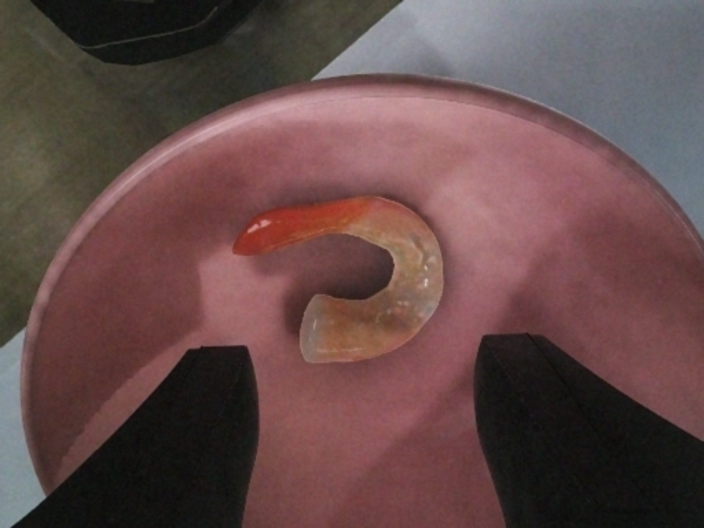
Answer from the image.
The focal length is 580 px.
The actual distance between the shrimp at 417,281 and the spot at 464,301 is close to 0.8in.
The camera is separated from the spot at 649,354 by 4.9in.
The scene depth at the spot at 527,128 is 3.8in.
In the comparison between the spot at 168,521 and the shrimp at 417,281, the closer to the camera is the spot at 168,521.
Measured from the camera, the closer of the spot at 464,301 and the spot at 513,387 is the spot at 513,387.
